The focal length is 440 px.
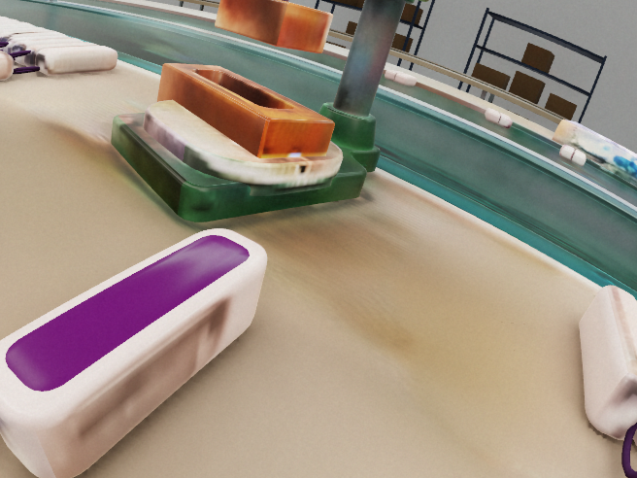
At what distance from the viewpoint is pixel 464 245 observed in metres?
0.30

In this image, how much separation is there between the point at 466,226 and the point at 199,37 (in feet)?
3.53

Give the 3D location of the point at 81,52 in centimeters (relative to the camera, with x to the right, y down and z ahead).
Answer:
(-28.9, -22.7, 45.3)

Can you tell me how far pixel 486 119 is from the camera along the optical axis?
3.724 ft

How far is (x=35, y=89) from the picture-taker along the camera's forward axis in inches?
15.10

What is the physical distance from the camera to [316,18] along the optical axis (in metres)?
0.25

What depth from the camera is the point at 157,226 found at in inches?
8.75

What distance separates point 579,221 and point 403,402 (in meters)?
0.50

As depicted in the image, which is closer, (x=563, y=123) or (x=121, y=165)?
(x=121, y=165)

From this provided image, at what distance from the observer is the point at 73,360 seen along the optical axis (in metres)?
0.09

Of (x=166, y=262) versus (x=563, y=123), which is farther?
(x=563, y=123)

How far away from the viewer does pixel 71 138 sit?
0.968 feet

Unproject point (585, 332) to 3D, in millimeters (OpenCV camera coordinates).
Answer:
(157, 54, 224)

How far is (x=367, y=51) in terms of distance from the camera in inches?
13.28

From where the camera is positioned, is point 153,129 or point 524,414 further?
point 153,129

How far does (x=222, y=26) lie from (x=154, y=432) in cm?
25.6

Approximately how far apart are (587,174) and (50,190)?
1100mm
